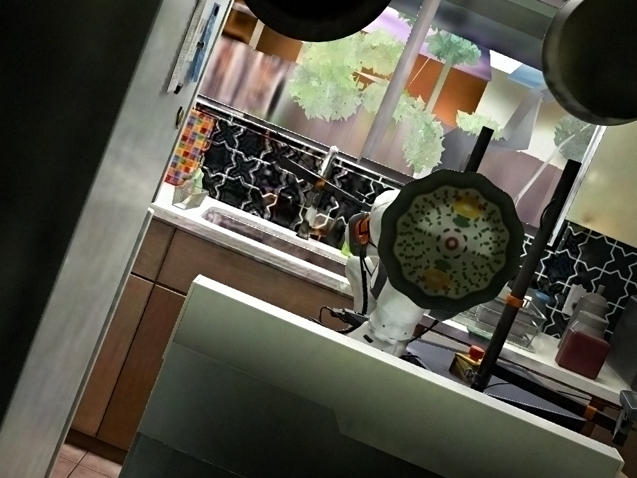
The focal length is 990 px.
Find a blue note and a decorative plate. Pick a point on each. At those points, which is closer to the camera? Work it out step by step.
Blue note: at (206, 39), depth ≈ 207.6 cm
Decorative plate: at (450, 265), depth ≈ 151.8 cm
Depths: 151.8 < 207.6
Answer: decorative plate
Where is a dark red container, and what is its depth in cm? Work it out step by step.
Location: (581, 347)
Opposite edges: (561, 344), (603, 363)
Size in pixels = √((603 - 561)² + (363 - 344)²) = 46 px
Real size ≈ 14.9 cm
Distance from the camera = focal length · real size / size in pixels = 990 · 14.9 / 46 = 320.7 cm
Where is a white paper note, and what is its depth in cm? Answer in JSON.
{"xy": [177, 71], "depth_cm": 188.8}
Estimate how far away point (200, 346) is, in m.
1.63
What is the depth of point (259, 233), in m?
3.82
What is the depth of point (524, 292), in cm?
242.0
